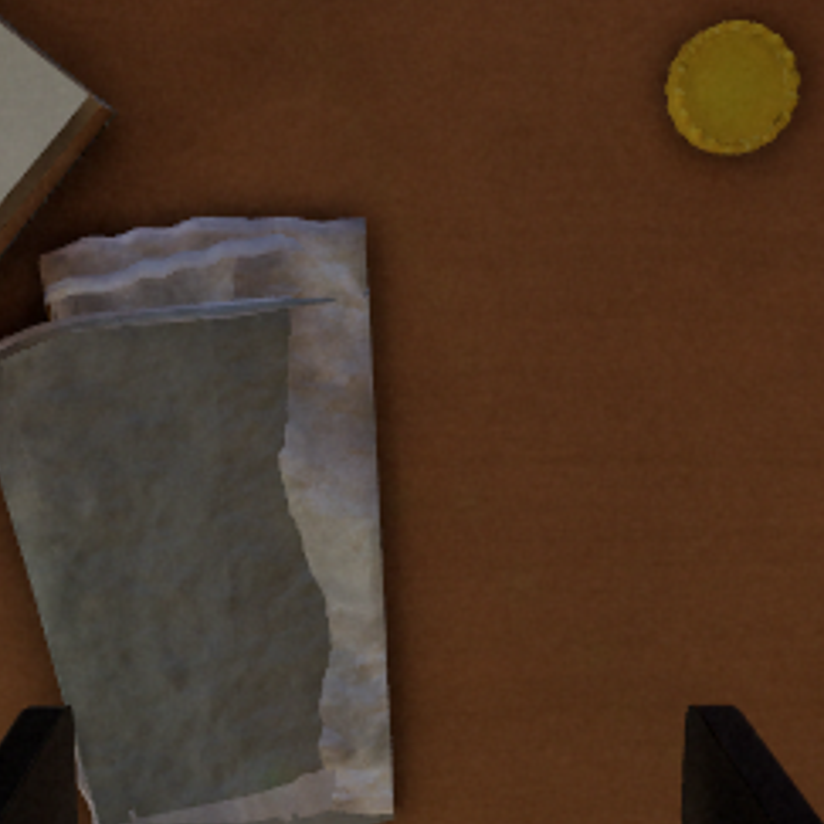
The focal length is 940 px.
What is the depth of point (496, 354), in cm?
24.1
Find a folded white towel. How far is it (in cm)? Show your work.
Location: (123, 456)
Edge pixels: (20, 548), (379, 530)
Apparent size = sqrt((379 - 20)^2 + (548 - 530)^2) = 359 px
Real size ≈ 8.7 cm
Depth = focal length * real size / apparent size = 940 * 8.7 / 359 = 22.8 cm
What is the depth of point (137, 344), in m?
0.222
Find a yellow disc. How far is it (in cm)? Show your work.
Location: (707, 100)
Edge pixels: (721, 152), (743, 21)
Apparent size = sqrt((743 - 721)^2 + (152 - 21)^2) = 133 px
Real size ≈ 3.2 cm
Depth = focal length * real size / apparent size = 940 * 3.2 / 133 = 22.6 cm
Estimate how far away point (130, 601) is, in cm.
22.9
